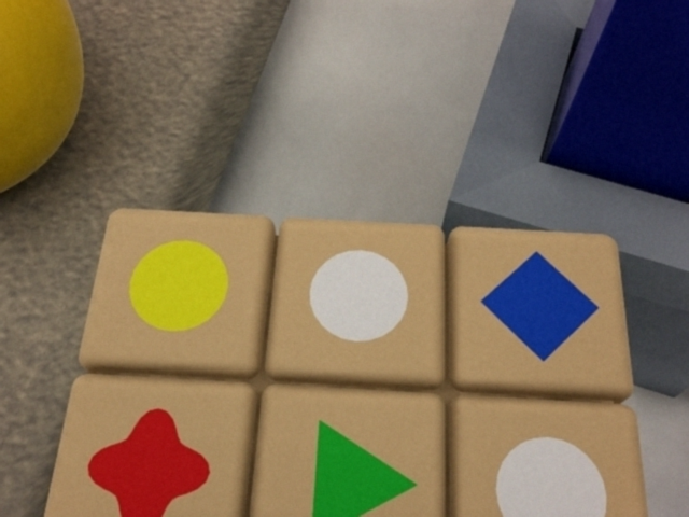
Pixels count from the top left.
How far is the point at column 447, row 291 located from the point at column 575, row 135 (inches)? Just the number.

4.9

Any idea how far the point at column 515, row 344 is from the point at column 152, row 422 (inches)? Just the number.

1.5

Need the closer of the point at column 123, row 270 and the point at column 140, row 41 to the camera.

point at column 123, row 270

